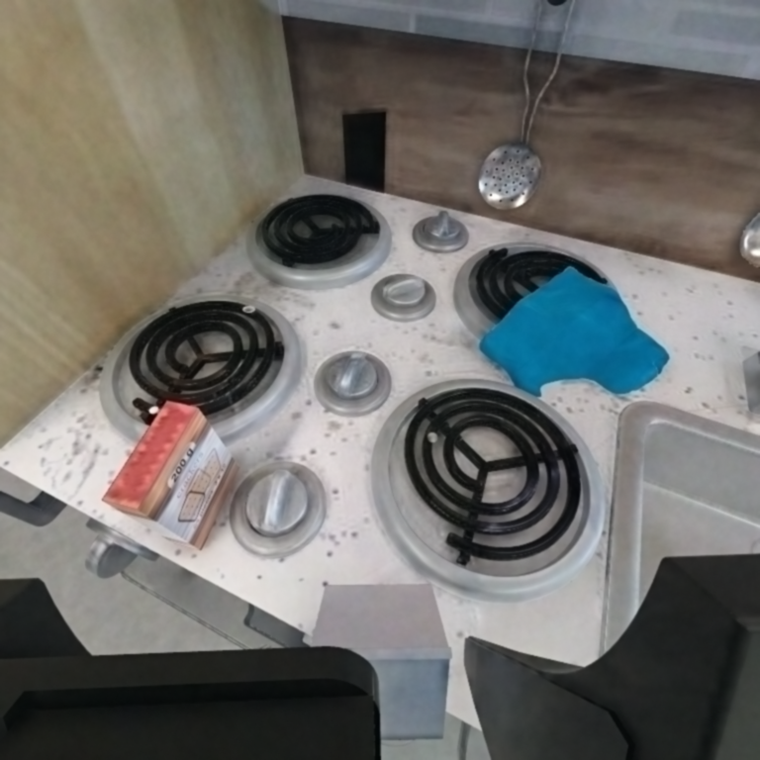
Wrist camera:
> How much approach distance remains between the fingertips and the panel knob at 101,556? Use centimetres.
10.7
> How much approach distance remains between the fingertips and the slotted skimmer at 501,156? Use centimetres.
26.7
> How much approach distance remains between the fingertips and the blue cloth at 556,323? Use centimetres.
16.2
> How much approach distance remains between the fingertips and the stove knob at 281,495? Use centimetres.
8.1
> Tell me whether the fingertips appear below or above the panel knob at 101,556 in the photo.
below
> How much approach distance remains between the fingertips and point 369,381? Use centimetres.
14.7
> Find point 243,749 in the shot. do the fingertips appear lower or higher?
higher
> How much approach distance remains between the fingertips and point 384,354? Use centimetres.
17.9
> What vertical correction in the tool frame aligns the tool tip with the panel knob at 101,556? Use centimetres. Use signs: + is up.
-4.3
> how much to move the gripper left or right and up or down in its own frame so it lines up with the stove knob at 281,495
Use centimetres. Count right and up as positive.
-4.6, 1.3
